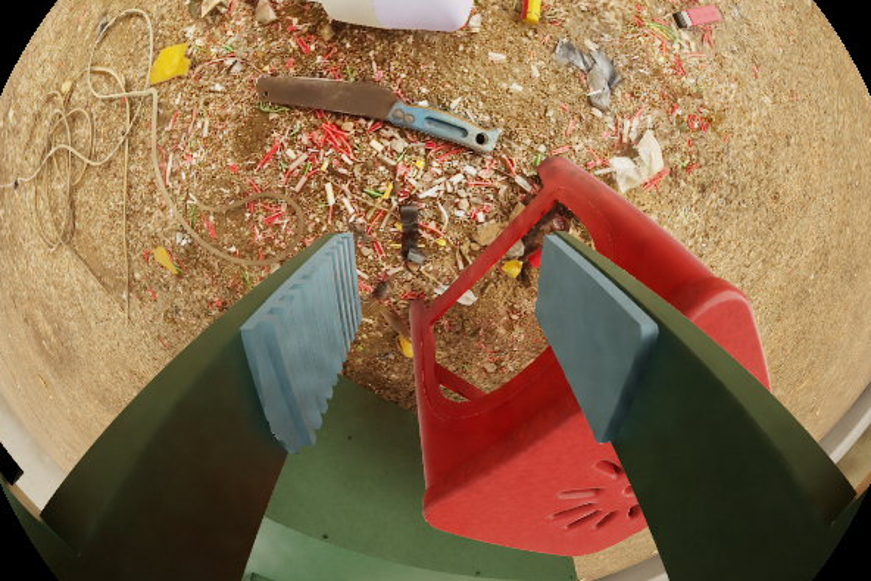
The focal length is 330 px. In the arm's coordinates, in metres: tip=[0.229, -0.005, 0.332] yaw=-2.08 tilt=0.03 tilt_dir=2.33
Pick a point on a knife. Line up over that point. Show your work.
Knife: at (374, 103)
Going straight down, the gripper lands at: (441, 173)
Gap right in the image ≈ -0.064 m
Gap up in the image ≈ 0.074 m
Image right, in the arm's axes = (cos(yaw), sin(yaw)) = (cos(-2.08), sin(-2.08)) = (-0.487, -0.873)
Image up, in the arm's axes = (-sin(yaw), cos(yaw)) = (0.873, -0.487)
Move = gap right * image right + gap up * image up = -0.064 * (-0.487, -0.873) + 0.074 * (0.873, -0.487) = (0.096, 0.020) m
New position = tip + move = (0.229, -0.005) + (0.096, 0.020) = (0.325, 0.015) m
Length of the move = sqrt(0.096^2 + 0.020^2) = 0.098 m
Lined up already (within 0.02 m)? 0.098 >= 0.02, so no
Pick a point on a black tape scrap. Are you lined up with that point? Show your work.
Black tape scrap: at (408, 252)
Going straight down, the gripper lands at: (441, 173)
Gap right in the image ≈ -0.037 m
Gap up in the image ≈ -0.084 m
Image right, in the arm's axes = (cos(yaw), sin(yaw)) = (cos(-2.08), sin(-2.08)) = (-0.487, -0.873)
Image up, in the arm's axes = (-sin(yaw), cos(yaw)) = (0.873, -0.487)
Move = gap right * image right + gap up * image up = -0.037 * (-0.487, -0.873) + (-0.084) * (0.873, -0.487) = (-0.055, 0.073) m
New position = tip + move = (0.229, -0.005) + (-0.055, 0.073) = (0.174, 0.068) m
Length of the move = sqrt((-0.055)^2 + 0.073^2) = 0.091 m
Lined up (within 0.02 m)? 0.091 >= 0.02, so no
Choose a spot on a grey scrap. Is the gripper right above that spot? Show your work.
Grey scrap: at (567, 53)
Going straight down, the gripper lands at: (441, 173)
Gap right in the image ≈ 0.129 m
Gap up in the image ≈ 0.136 m
Image right, in the arm's axes = (cos(yaw), sin(yaw)) = (cos(-2.08), sin(-2.08)) = (-0.487, -0.873)
Image up, in the arm's axes = (-sin(yaw), cos(yaw)) = (0.873, -0.487)
Move = gap right * image right + gap up * image up = 0.129 * (-0.487, -0.873) + 0.136 * (0.873, -0.487) = (0.056, -0.179) m
New position = tip + move = (0.229, -0.005) + (0.056, -0.179) = (0.285, -0.184) m
Length of the move = sqrt(0.056^2 + (-0.179)^2) = 0.188 m
Lined up (within 0.02 m)? 0.188 >= 0.02, so no
